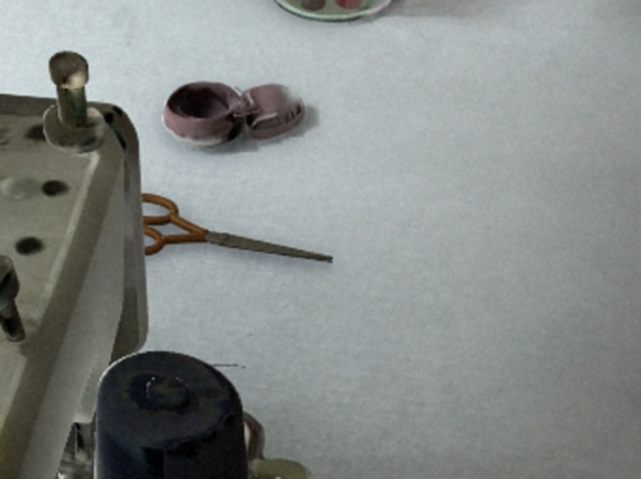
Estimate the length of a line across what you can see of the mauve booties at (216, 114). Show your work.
True size: about 9.2 cm
Edge pixels: (163, 114), (304, 114)
Apparent size = 304 - 163 = 141 px
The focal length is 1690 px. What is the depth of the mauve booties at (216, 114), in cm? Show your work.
Distance = focal length * true size / apparent size = 1690 * 9.2 / 141 = 110.3 cm
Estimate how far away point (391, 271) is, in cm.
100.0
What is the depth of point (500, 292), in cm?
98.4
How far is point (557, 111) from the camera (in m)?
1.10
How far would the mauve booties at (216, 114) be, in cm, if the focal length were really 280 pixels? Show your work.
Distance = focal length * true size / apparent size = 280 * 9.2 / 141 = 18.3 cm
